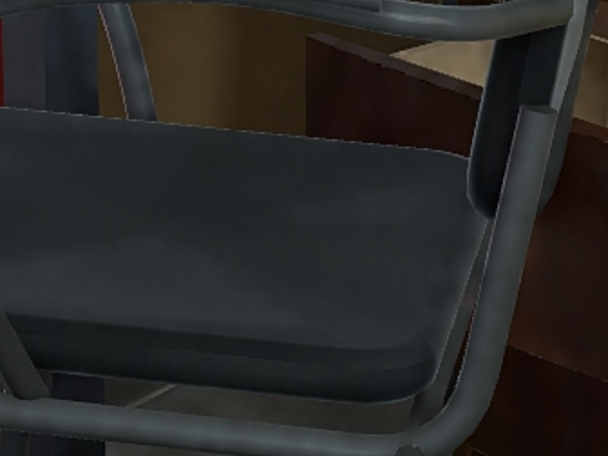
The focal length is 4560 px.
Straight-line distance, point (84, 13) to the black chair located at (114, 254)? Around 49 centimetres.
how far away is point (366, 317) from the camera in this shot Around 284 centimetres.
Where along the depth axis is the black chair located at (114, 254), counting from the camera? Around 294 centimetres.
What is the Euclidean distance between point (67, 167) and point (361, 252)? Around 24 centimetres.
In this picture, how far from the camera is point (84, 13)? Around 339 centimetres.
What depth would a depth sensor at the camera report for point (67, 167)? Around 309 centimetres.
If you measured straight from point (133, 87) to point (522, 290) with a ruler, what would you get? Around 31 centimetres.
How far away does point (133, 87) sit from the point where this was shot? Around 321 centimetres.
